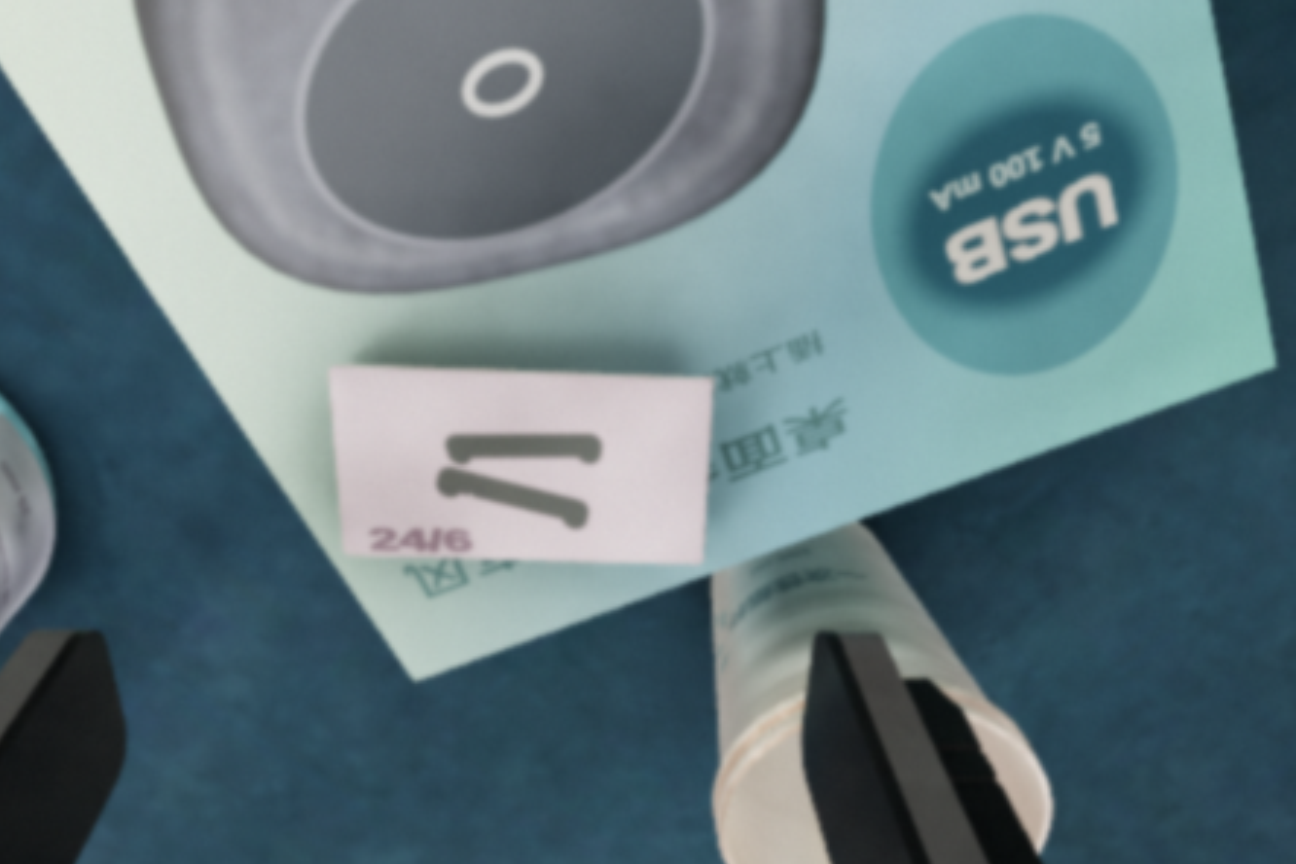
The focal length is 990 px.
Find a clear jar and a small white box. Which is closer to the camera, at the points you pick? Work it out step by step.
Clear jar: pixel (13, 544), depth ≈ 26.1 cm
Small white box: pixel (480, 459), depth ≈ 15.4 cm
Comparison: 15.4 < 26.1
Closer to the camera: small white box
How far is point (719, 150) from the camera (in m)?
0.15
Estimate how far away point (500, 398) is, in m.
0.15
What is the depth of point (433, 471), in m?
0.15
